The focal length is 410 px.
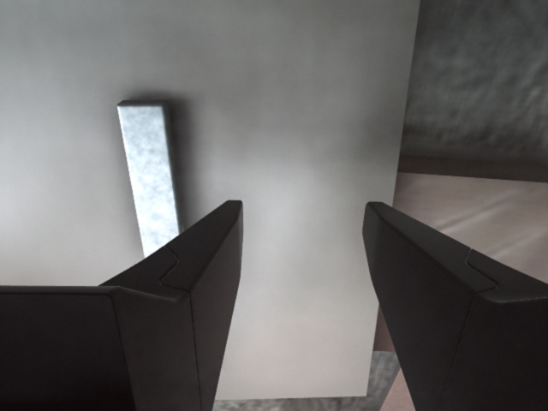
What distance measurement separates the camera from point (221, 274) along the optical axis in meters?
0.08

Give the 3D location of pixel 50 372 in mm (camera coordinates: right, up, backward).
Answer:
(-23, -17, -42)

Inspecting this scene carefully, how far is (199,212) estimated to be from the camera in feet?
0.46

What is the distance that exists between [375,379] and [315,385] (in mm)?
80

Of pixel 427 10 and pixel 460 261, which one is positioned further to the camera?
pixel 427 10

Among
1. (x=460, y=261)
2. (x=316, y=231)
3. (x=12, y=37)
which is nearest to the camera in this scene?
(x=460, y=261)

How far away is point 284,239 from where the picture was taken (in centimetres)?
14.5

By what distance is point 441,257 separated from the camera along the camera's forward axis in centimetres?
7.4

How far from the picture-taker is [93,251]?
14.5 cm

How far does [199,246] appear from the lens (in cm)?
7.8

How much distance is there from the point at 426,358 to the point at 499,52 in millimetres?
130

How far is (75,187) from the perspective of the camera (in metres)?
0.13

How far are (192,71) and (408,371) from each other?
9.6cm

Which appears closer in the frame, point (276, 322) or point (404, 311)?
point (404, 311)

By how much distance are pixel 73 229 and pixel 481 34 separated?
165mm

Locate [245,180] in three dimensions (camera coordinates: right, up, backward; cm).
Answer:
(-0.9, 0.8, -13.4)

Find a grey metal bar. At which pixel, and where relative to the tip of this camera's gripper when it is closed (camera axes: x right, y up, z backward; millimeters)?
(145, 171), offset (-48, 14, -12)

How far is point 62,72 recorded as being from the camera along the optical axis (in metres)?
0.12
